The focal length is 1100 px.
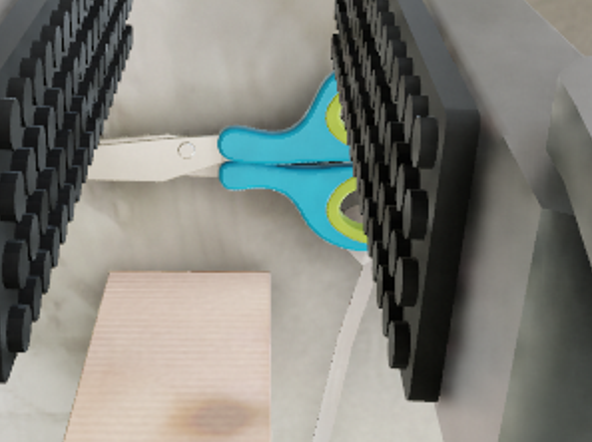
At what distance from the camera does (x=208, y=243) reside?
14.36 inches

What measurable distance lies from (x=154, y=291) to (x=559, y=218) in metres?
0.310

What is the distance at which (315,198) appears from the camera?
34.5cm

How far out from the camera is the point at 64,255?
36.5cm

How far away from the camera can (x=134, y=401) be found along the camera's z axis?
29.8cm

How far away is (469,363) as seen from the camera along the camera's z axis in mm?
63

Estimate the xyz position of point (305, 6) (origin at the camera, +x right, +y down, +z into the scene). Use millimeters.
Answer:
(3, -64, 331)

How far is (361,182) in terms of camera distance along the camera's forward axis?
0.309 feet

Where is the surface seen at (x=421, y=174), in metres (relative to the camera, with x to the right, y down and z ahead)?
(0.008, -0.003, 0.070)

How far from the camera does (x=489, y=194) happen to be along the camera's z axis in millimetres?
60

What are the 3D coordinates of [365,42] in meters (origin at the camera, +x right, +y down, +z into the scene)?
(0.006, -0.015, 0.096)

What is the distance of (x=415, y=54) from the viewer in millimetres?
75

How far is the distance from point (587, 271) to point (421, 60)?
26 mm

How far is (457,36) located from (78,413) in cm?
23.8

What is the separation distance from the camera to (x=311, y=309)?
376mm
